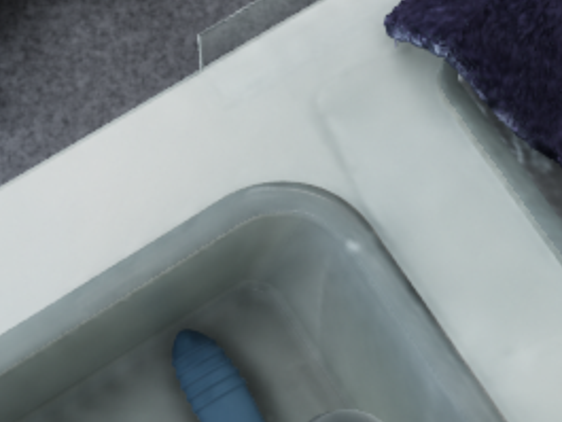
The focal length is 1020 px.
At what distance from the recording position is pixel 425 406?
1.209 feet

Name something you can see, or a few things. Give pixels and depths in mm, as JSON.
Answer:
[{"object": "blue handled spoon", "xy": [217, 414], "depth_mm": 398}]

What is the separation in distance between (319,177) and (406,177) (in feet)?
0.10

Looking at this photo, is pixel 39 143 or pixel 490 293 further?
pixel 39 143

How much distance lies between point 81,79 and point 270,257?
71.0cm

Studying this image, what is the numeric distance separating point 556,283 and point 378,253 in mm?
65

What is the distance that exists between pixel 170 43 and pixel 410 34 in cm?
72.9

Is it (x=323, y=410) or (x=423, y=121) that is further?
(x=323, y=410)

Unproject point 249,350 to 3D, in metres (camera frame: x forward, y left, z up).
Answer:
(0.421, 0.013, -0.058)

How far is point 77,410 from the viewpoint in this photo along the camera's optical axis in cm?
41.2

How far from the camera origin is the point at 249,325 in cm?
42.4

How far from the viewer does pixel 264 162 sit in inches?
14.80

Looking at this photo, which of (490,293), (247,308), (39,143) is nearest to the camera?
(490,293)

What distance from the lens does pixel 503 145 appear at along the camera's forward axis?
0.38m

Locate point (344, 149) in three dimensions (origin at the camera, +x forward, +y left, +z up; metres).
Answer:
(0.378, -0.024, 0.023)

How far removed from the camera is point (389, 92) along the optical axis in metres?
0.39

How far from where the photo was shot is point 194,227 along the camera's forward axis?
36.3 cm

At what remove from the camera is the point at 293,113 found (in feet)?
1.25
